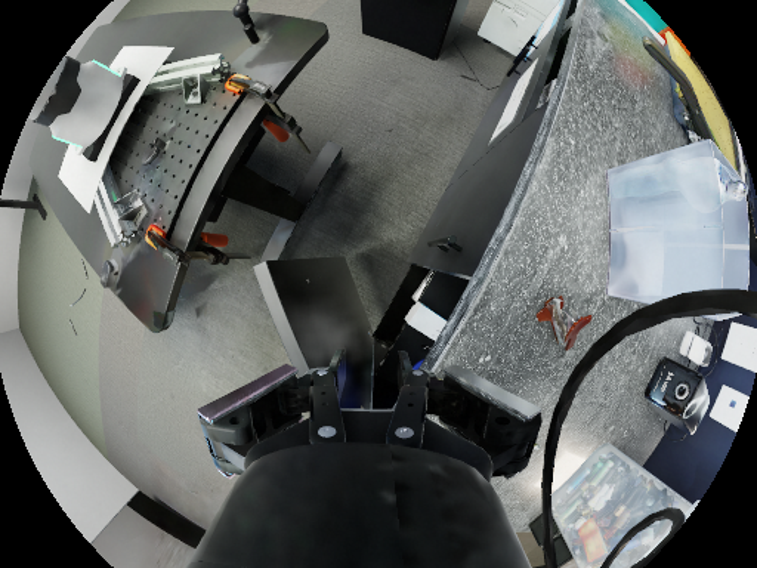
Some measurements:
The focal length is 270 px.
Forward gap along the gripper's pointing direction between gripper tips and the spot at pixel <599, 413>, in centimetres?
Around 6 centimeters to go.
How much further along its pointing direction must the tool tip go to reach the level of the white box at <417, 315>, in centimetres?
39 centimeters.
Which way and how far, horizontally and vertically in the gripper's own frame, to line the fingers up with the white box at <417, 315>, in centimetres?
Aligning the claw with the white box at <417, 315> in the tool frame takes 9 centimeters to the right and 6 centimeters down.
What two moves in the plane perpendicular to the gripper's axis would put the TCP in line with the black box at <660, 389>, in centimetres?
Correction is 43 centimeters to the right and 11 centimeters down.
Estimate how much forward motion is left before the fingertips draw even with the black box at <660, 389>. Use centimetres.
The black box at <660, 389> is 3 centimeters ahead.
